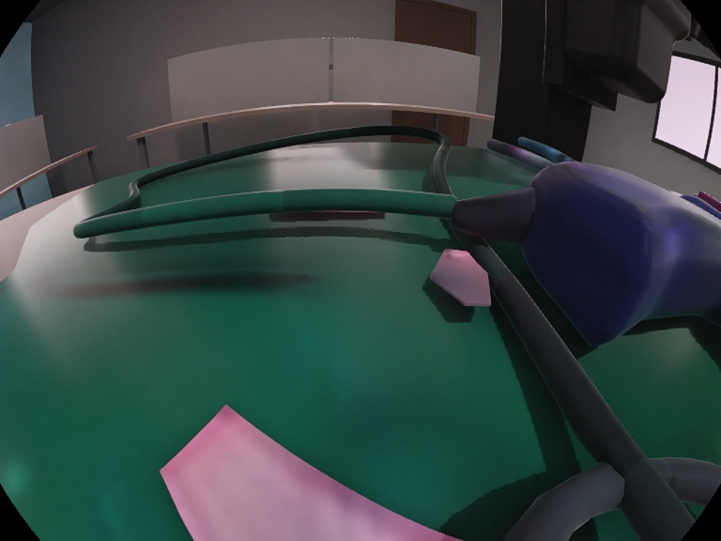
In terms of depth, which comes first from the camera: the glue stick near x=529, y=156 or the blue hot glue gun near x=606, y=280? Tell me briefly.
The blue hot glue gun, it seems.

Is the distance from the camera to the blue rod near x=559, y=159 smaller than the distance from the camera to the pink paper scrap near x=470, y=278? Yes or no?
No

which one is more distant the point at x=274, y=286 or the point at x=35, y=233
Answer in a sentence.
The point at x=35, y=233 sits farther back.

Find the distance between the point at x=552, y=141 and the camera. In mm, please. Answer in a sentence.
I'd say 431 mm.

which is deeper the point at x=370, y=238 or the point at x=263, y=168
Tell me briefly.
Probably the point at x=263, y=168.

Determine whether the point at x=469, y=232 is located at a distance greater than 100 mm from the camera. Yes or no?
No

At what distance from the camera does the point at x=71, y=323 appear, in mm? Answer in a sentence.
The point at x=71, y=323 sits about 36 mm away.

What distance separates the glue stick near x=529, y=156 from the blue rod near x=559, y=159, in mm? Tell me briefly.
approx 20 mm

